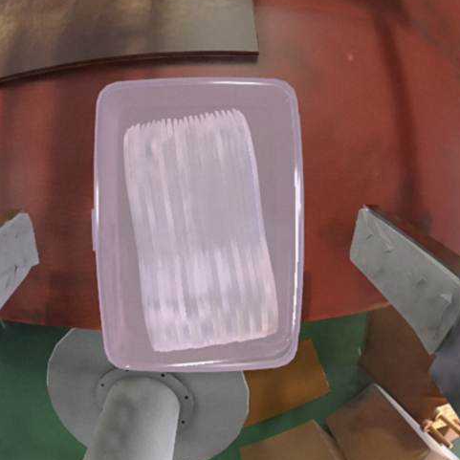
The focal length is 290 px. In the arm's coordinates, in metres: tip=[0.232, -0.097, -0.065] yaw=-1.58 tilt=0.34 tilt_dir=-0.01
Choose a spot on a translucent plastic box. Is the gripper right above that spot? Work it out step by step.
Translucent plastic box: pixel (171, 144)
Spot straight below the gripper: (193, 236)
Offset right in the picture: about -0.005 m
Offset up in the picture: about 0.024 m
Picture right, in the arm's axes = (cos(yaw), sin(yaw)) = (cos(-1.58), sin(-1.58)) = (-0.009, -1.000)
Picture up, in the arm's axes = (-sin(yaw), cos(yaw)) = (1.000, -0.009)
Move = offset right * picture right + offset up * picture up = -0.005 * (-0.009, -1.000) + 0.024 * (1.000, -0.009) = (0.024, 0.005) m
Target = tip + move = (0.232, -0.097) + (0.024, 0.005) = (0.256, -0.092) m
Length of the move = sqrt(0.024^2 + 0.005^2) = 0.025 m
Lined up (within 0.02 m)? 0.025 >= 0.02, so no
